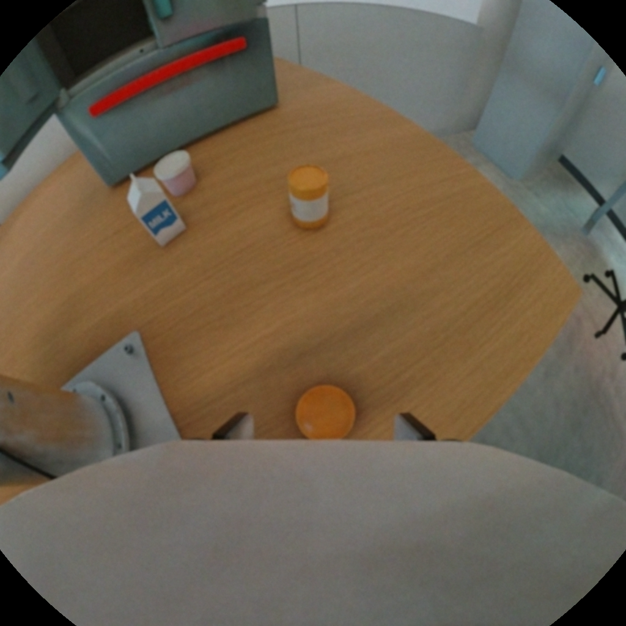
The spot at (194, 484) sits 4 centimetres from the camera.
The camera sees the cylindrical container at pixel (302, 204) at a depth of 27 centimetres.
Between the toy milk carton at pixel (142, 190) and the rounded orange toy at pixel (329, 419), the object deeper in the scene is the toy milk carton.
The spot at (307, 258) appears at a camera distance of 30 centimetres.
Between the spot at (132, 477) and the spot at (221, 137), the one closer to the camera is the spot at (132, 477).
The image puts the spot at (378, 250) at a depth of 30 centimetres.
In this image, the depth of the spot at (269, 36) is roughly 28 centimetres.
